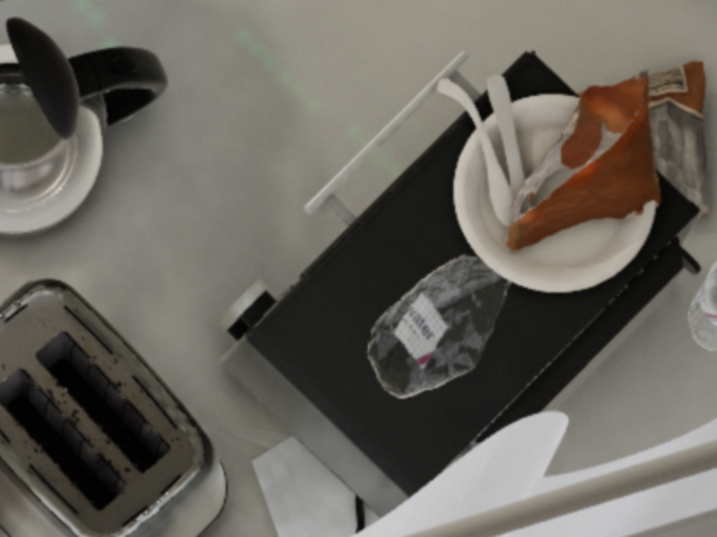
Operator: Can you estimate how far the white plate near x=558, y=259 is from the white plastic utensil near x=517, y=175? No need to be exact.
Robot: distance from the white plastic utensil near x=517, y=175 to the white plate near x=558, y=259 is roughly 8 centimeters
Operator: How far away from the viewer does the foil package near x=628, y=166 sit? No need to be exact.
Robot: From where the picture was taken, the foil package near x=628, y=166 is about 441 centimeters away.
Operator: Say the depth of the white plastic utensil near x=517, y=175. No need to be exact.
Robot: The photo places the white plastic utensil near x=517, y=175 at a depth of 444 centimeters.
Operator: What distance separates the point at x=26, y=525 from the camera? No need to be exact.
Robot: The point at x=26, y=525 sits 447 centimeters from the camera.
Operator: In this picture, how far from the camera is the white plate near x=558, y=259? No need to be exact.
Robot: From the lens, the white plate near x=558, y=259 is about 444 centimeters away.
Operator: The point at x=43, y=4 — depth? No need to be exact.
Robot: The distance between the camera and the point at x=43, y=4 comes out to 468 centimeters.
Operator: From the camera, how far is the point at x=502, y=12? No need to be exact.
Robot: The distance from the camera to the point at x=502, y=12 is 470 centimeters.
